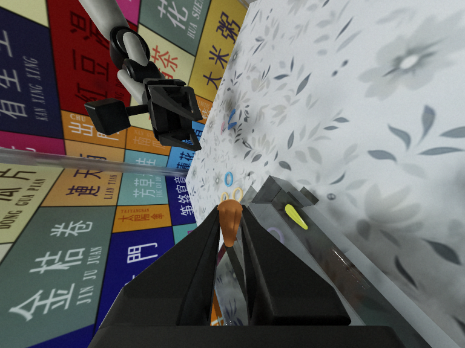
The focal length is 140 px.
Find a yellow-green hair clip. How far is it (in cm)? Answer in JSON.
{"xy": [291, 213], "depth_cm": 22.9}
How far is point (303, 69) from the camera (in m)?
0.249
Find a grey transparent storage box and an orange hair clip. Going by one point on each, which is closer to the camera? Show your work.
Grey transparent storage box: at (361, 284), depth ~ 16.0 cm
Orange hair clip: at (230, 225), depth ~ 10.6 cm
Depths: 10.6 < 16.0
Closer: orange hair clip
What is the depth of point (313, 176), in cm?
21.7
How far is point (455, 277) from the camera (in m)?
0.117
